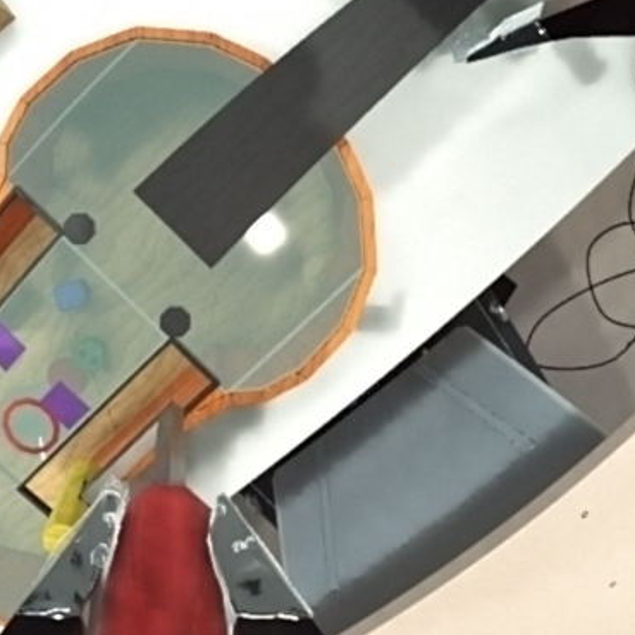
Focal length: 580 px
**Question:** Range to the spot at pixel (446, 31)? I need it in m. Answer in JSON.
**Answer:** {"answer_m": 0.168}

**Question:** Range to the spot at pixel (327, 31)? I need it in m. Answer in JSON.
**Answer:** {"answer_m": 0.164}

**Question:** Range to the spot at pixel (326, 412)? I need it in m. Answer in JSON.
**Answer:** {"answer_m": 0.267}

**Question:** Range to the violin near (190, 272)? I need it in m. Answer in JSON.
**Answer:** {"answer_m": 0.183}

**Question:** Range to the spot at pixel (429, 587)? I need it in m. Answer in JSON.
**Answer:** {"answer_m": 0.333}

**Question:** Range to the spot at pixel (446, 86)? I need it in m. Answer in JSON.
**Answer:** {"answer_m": 0.239}

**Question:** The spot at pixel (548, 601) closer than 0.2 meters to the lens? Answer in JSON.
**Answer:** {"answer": false}

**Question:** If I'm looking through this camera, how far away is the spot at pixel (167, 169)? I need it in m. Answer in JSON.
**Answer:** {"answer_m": 0.167}

